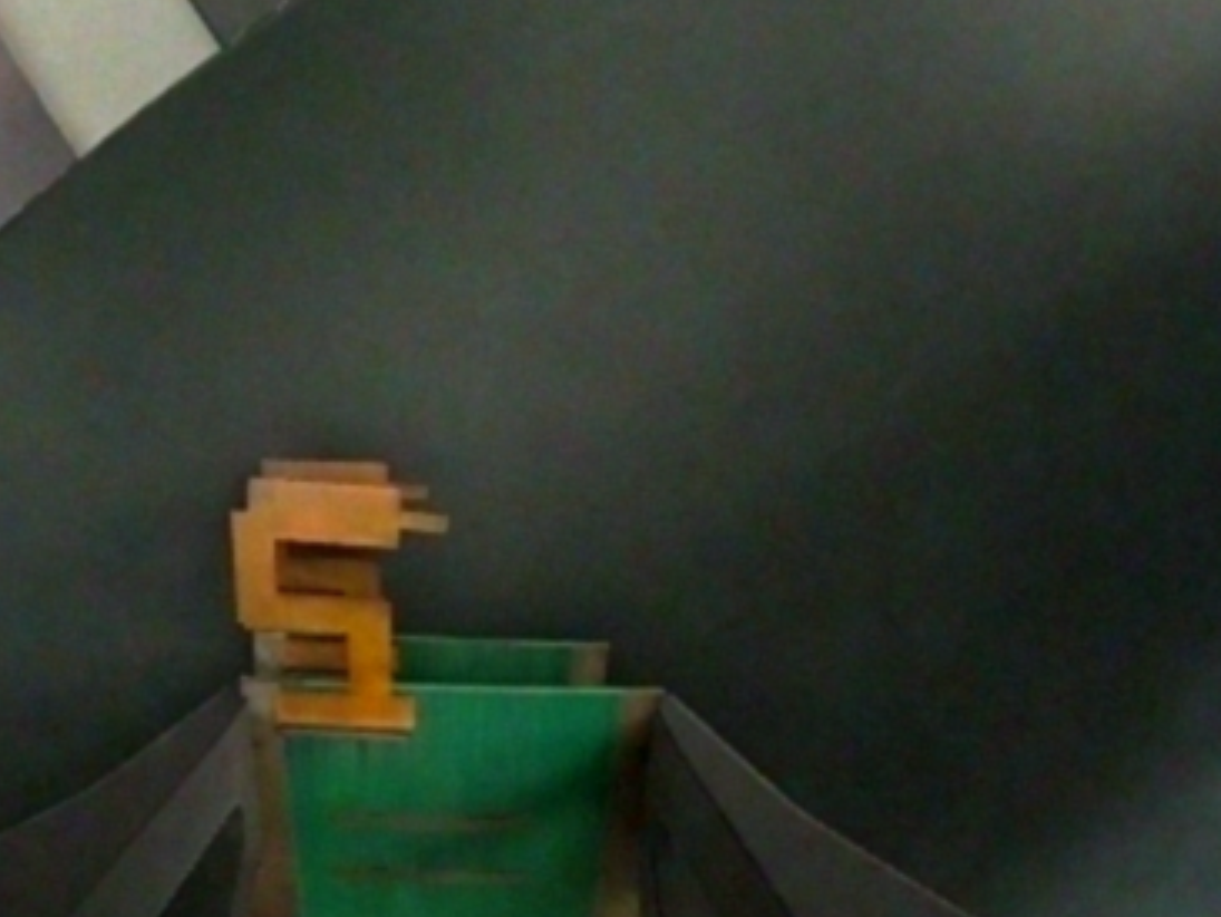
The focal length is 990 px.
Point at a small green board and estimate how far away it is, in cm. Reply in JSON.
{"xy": [349, 771], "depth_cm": 10.7}
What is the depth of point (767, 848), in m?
0.072
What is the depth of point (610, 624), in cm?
12.9
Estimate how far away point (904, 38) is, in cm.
10.4
